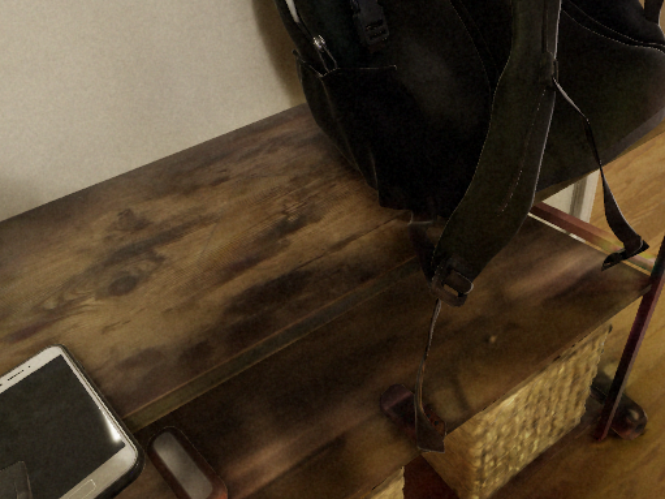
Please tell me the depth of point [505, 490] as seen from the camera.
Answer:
889 millimeters
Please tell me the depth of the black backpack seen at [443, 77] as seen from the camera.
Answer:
419 millimeters
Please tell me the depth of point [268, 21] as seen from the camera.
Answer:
613 millimeters
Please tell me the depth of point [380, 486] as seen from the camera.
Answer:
617 millimeters
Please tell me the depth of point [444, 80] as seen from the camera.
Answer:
419 millimeters
